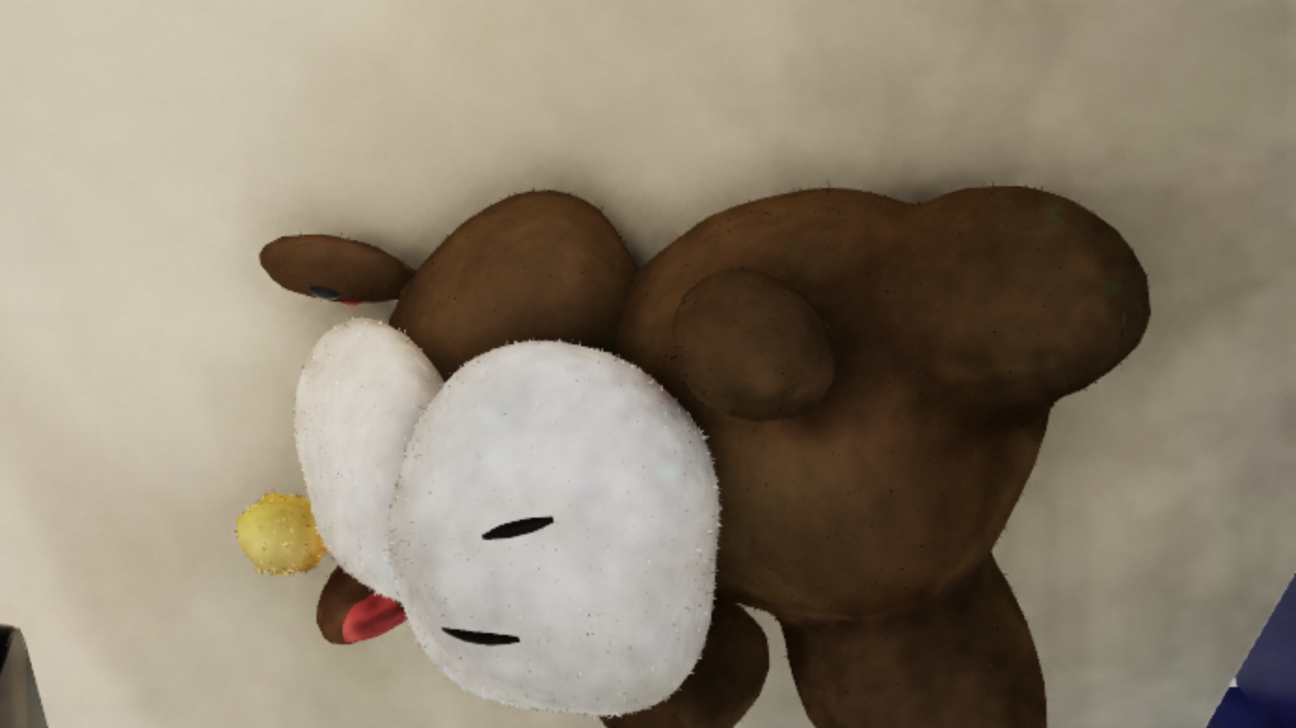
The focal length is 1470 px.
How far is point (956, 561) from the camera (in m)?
0.12
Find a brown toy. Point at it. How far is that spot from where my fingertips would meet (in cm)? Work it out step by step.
Where the fingertips would meet: pixel (663, 610), depth ≈ 10.7 cm
Brown toy: pixel (568, 548), depth ≈ 10.2 cm
Forward = object depth − fingertip depth = 10.2 − 10.7 = -0.5 cm
Right of the fingertips ≈ -0.7 cm
Down from the fingertips ≈ -0.6 cm
Total distance = √(forward² + right² + down²) = √((-0.5)² + (-0.7)² + (-0.6)²) = 1.0 cm
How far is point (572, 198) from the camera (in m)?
0.12
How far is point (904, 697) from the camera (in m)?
0.12
